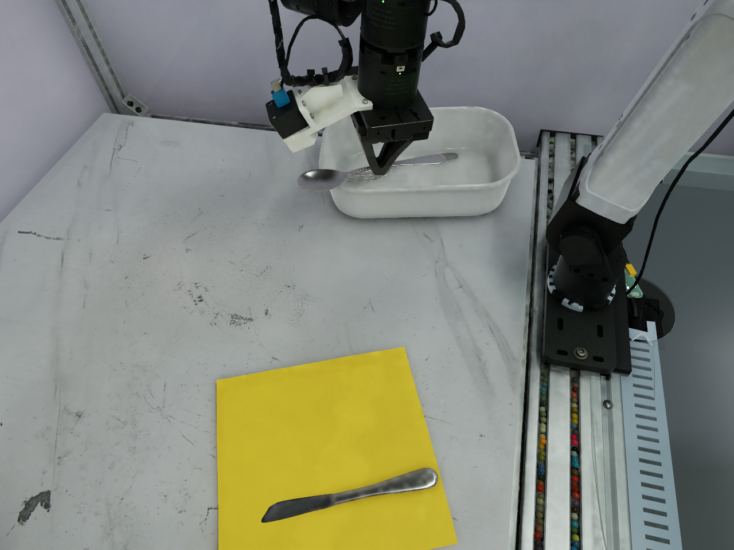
[request] what's the gap in depth from the yellow square sheet at 310,445 to the silver utensil at 319,176
I need it in mm. Format: JSON
[reply] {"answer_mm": 80}
[request] How far away from the viewer does the point at 662,159 sit, in mm? Format: JSON
[reply] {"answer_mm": 403}
[request] How do the point at 649,145 and the point at 463,490 compare, which is closer to the camera? Format: JSON
[reply] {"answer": "point at 649,145"}
[request] The point at 402,484 or the point at 58,150: which one is nearer the camera? Format: JSON
[reply] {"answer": "point at 402,484"}
[request] distance camera the point at 104,100
I need it in mm. Format: JSON
[reply] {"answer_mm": 914}
[request] What's the range from the camera to the point at 491,131, in mm? Format: JSON
[reply] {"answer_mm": 726}
[request] What is the true 3D distance from the yellow square sheet at 310,445 to the silver utensil at 319,176, in mm? Format: JSON
[reply] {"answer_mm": 286}
